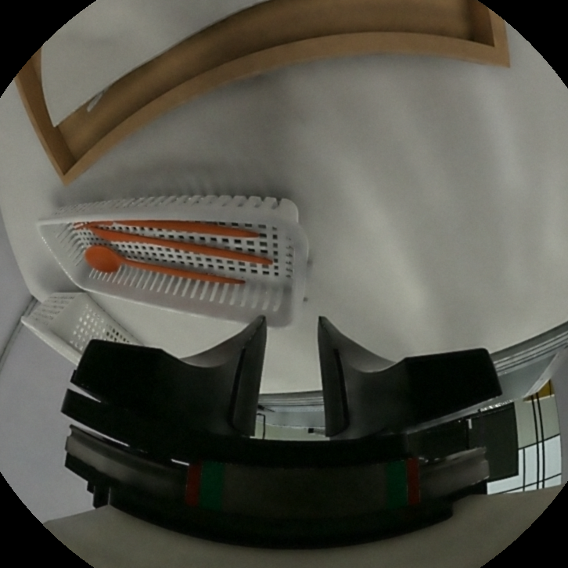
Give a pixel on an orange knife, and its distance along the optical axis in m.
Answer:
(222, 253), 0.172 m

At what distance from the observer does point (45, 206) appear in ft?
0.553

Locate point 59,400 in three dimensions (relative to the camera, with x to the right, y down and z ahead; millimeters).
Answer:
(-768, 395, 474)

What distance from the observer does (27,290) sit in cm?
43.7

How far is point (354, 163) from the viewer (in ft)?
0.375

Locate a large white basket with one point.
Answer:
(64,320)

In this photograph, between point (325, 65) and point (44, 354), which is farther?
point (44, 354)

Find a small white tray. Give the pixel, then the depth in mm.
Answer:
(216, 210), 108 mm

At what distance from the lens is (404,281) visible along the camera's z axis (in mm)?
174

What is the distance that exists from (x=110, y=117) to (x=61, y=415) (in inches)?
36.38

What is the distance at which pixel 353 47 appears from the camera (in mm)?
53

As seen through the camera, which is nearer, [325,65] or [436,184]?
[325,65]

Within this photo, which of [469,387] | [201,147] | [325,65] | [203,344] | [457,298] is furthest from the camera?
[203,344]

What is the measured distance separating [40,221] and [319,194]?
0.248m

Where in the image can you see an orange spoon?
(95, 253)

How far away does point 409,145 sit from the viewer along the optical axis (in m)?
0.098

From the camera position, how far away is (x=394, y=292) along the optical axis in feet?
0.613

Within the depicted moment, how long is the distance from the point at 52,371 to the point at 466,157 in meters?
1.053

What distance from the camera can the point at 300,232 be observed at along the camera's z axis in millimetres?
110

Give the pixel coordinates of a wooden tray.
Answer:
(58, 161)

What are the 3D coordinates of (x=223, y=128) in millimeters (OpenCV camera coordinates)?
(-34, -87, 109)

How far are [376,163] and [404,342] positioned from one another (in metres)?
0.211
